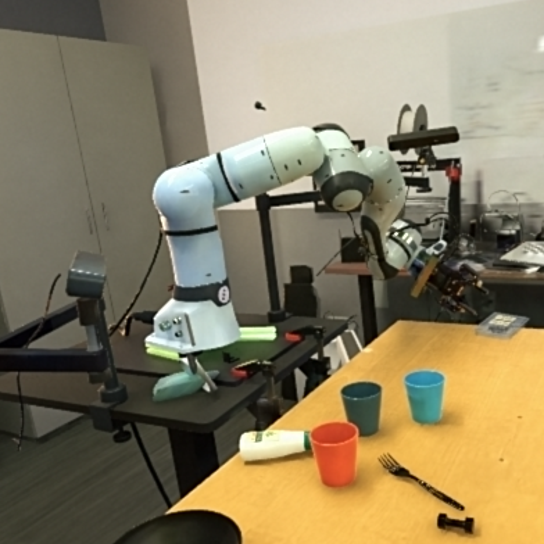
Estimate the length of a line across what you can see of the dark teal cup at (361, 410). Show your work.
True span ≈ 10.5 cm
Opposite edges: (361, 381), (361, 436)
Span in pixels = 436 − 381 = 55 px
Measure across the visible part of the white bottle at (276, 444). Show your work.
True span ≈ 10.9 cm
Opposite edges: (240, 447), (303, 442)
Span in pixels = √((303 − 240)² + (447 − 442)²) = 63 px
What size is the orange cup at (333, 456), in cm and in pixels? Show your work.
True span ≈ 10.3 cm
Opposite edges: (333, 422), (333, 486)
Span in pixels = 486 − 422 = 64 px
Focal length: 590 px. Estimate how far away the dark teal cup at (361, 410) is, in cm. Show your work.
Depth = focal length × true span ÷ span in pixels = 590 × 10.5 ÷ 55 = 112.6 cm
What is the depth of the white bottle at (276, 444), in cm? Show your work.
Depth = focal length × true span ÷ span in pixels = 590 × 10.9 ÷ 63 = 102.1 cm
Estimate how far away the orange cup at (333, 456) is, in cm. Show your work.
Depth = focal length × true span ÷ span in pixels = 590 × 10.3 ÷ 64 = 95.0 cm
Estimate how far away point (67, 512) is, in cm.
222.6
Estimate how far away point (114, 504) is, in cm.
225.5
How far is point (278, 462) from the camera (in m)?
1.023
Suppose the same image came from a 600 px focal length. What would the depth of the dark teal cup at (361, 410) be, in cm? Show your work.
Depth = focal length × true span ÷ span in pixels = 600 × 10.5 ÷ 55 = 114.5 cm
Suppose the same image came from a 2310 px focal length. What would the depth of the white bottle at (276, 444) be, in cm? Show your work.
Depth = focal length × true span ÷ span in pixels = 2310 × 10.9 ÷ 63 = 399.7 cm
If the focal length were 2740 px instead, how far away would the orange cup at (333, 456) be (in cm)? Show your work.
Depth = focal length × true span ÷ span in pixels = 2740 × 10.3 ÷ 64 = 441.0 cm
